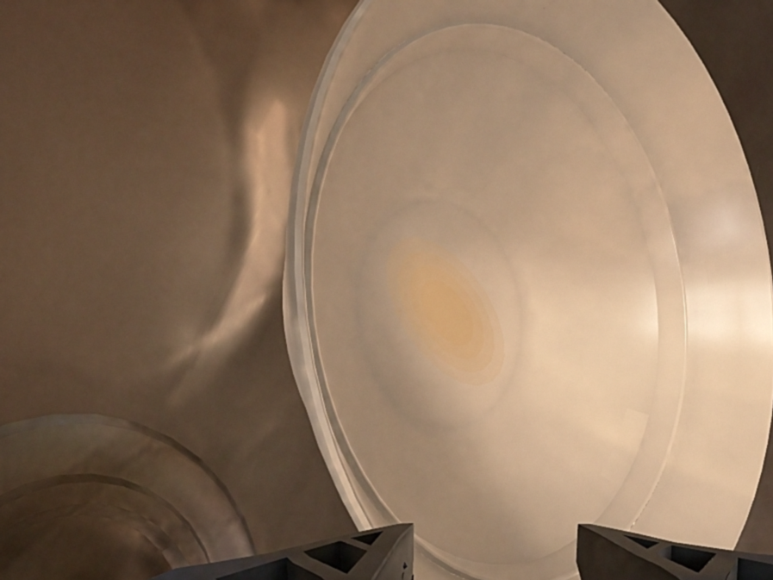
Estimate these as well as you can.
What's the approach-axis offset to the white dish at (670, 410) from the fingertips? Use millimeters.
188 mm.
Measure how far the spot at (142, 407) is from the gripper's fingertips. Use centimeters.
16.1 cm.
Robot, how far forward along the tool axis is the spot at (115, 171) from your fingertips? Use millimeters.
147 mm.
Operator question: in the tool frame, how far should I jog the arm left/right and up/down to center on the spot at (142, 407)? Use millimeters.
82 mm left and 17 mm down.
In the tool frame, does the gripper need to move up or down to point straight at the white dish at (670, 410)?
Down.
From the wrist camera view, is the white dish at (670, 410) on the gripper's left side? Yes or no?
No.
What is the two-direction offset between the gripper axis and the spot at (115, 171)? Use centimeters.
8.9 cm left and 4.2 cm up.
